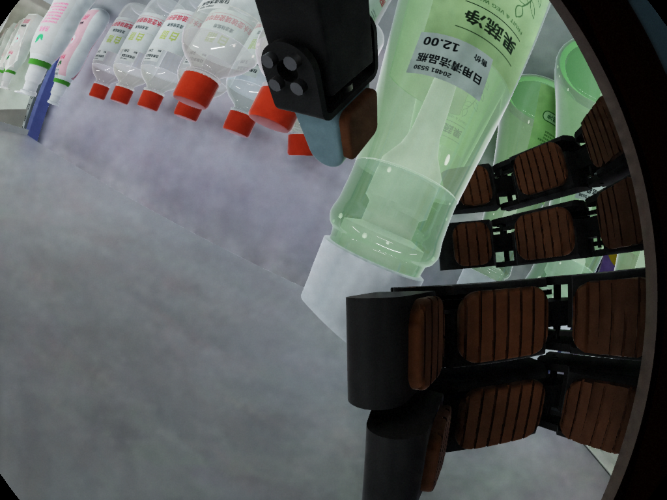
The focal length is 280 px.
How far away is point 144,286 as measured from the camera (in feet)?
0.43

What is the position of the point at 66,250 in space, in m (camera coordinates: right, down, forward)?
(-0.158, 0.001, 0.110)

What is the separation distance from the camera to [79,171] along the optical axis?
0.26m

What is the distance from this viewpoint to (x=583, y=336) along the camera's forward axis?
0.04 m

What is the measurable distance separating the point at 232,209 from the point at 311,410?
0.841 ft

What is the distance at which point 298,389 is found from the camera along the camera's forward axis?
0.372 ft

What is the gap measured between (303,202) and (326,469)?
0.26 metres

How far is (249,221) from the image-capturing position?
304 millimetres

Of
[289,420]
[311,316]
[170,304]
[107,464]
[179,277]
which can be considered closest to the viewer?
[107,464]

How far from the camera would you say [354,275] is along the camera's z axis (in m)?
0.09

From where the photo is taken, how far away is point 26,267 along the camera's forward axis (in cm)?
7.5

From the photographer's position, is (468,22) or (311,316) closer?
(468,22)

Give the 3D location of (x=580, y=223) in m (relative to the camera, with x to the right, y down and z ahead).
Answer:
(0.087, -0.009, 0.070)

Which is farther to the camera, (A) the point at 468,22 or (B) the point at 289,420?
(B) the point at 289,420

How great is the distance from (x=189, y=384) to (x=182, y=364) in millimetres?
11

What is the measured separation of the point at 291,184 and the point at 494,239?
0.764 feet

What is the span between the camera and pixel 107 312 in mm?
93

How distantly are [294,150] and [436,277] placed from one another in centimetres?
20.0

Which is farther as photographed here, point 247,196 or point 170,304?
point 247,196

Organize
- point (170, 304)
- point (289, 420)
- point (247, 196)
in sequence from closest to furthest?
point (289, 420) < point (170, 304) < point (247, 196)

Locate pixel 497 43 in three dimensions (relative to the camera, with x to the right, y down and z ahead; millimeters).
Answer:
(58, -72, 66)

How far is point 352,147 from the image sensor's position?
7.9 centimetres

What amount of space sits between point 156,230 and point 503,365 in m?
0.27
